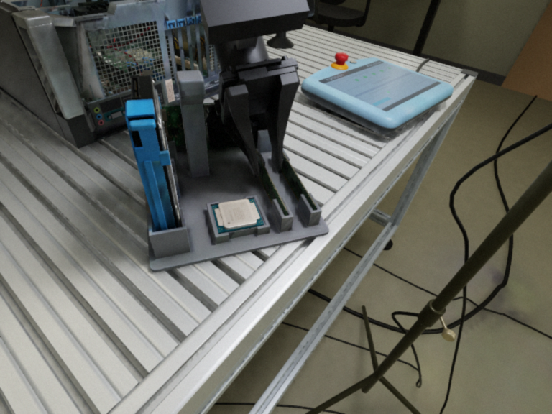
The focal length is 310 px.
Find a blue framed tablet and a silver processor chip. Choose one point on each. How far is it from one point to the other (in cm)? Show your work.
Blue framed tablet: pixel (365, 83), depth ≈ 61.9 cm
Silver processor chip: pixel (233, 217), depth ≈ 35.8 cm
Difference across the image ≈ 34.7 cm
Depth difference = 61.9 - 35.8 = 26.1 cm
Distance = √(difference across the image² + depth difference²) = √(34.7² + 26.1²) = 43.4 cm
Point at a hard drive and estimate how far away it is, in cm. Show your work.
Position in the image: (146, 112)
Edge pixels: (134, 155), (168, 149)
Size in the image = √((168 - 134)² + (155 - 149)²) = 35 px
Physical size ≈ 2.8 cm
Distance = focal length × physical size / size in the image = 310 × 2.8 / 35 = 24.8 cm
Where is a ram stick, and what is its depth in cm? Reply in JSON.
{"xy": [272, 187], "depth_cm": 39.0}
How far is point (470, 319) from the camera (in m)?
1.143
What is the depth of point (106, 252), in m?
0.335
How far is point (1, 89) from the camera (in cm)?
57.0
